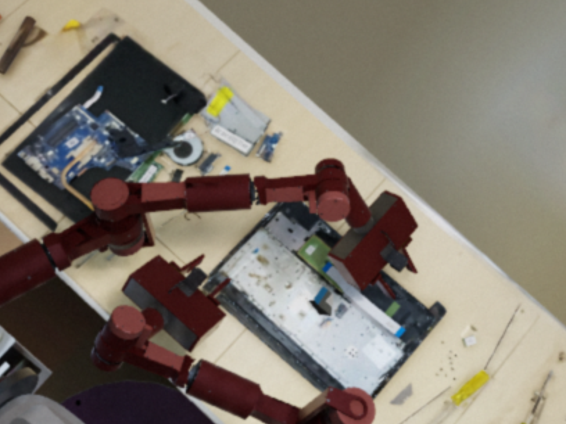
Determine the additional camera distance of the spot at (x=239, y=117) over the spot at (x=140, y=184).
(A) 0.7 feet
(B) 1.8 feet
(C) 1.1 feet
(C) 1.1 feet
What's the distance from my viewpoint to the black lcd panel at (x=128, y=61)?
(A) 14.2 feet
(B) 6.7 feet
(B) 6.7 feet
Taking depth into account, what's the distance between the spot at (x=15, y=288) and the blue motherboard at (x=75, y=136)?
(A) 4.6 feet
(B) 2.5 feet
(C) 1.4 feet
(C) 1.4 feet
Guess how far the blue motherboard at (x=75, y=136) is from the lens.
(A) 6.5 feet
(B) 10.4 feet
(A) 6.5 feet
